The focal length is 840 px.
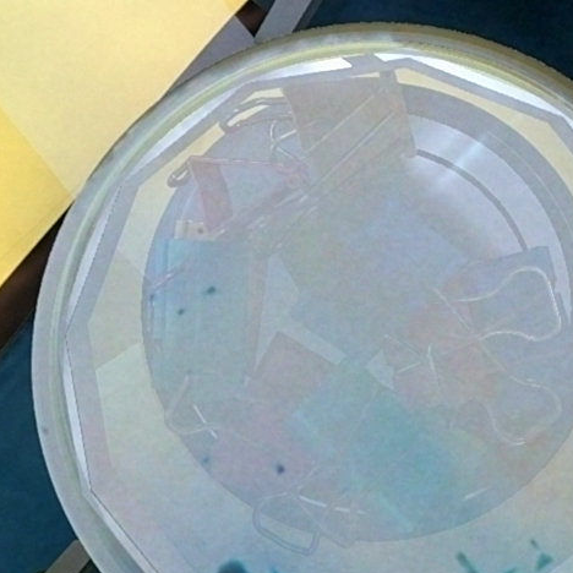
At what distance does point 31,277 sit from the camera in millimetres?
192

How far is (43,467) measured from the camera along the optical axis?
0.658 feet

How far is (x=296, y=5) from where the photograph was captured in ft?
0.443

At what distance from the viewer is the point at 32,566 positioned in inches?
8.00

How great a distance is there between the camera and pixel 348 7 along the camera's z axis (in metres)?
0.182

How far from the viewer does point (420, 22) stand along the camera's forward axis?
18.1 centimetres

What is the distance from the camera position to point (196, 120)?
4.83 inches

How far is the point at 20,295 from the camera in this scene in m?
0.193
